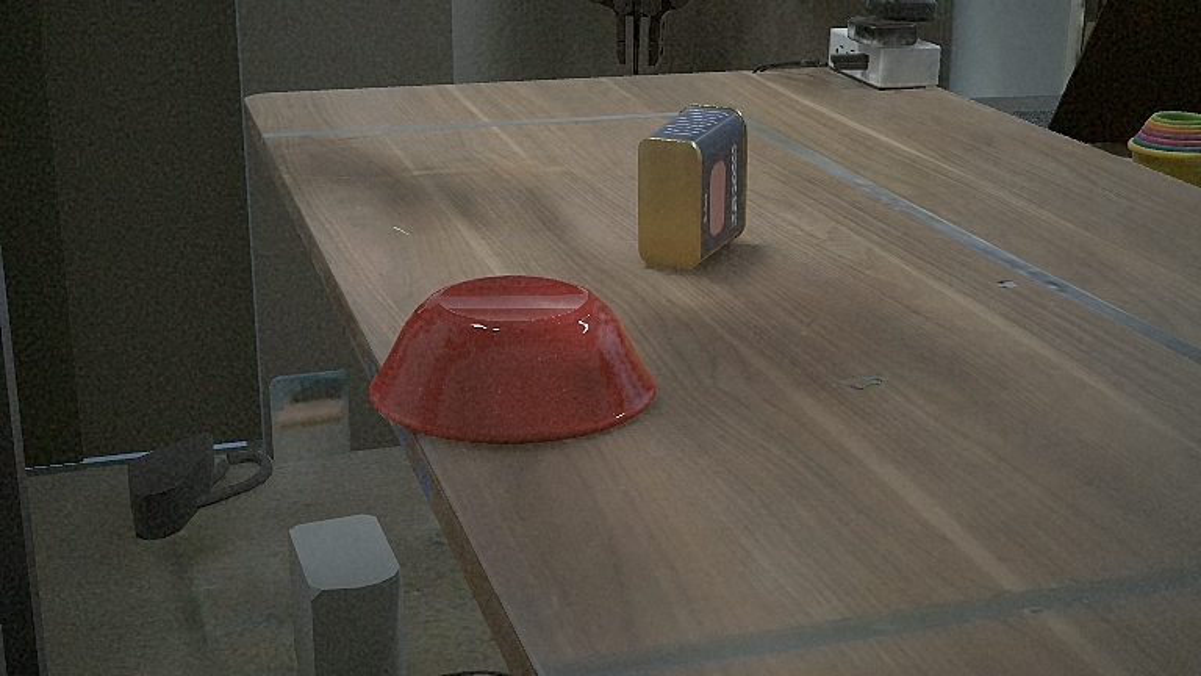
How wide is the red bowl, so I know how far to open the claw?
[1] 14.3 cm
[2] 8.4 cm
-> 1
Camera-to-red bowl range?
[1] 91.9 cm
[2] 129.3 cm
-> 1
